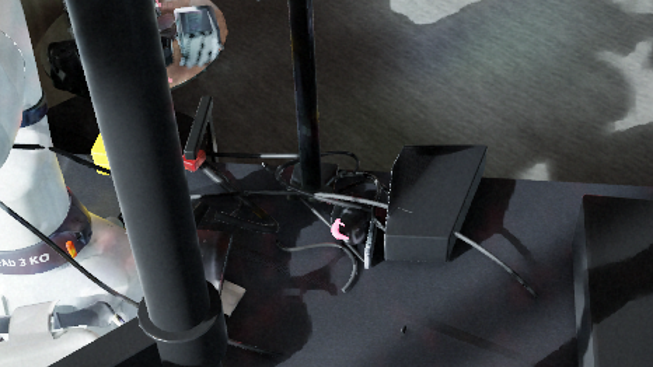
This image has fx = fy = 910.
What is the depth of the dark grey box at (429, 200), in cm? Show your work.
True span: about 10.1 cm
Endpoints: (389, 196), (469, 205)
Span in the image = sqrt((469 - 389)^2 + (205 - 196)^2) = 81 px
Depth = focal length * true span / span in the image = 910 * 10.1 / 81 = 113.5 cm
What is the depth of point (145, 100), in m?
0.420
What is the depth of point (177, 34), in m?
2.120
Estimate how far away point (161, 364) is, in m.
0.553
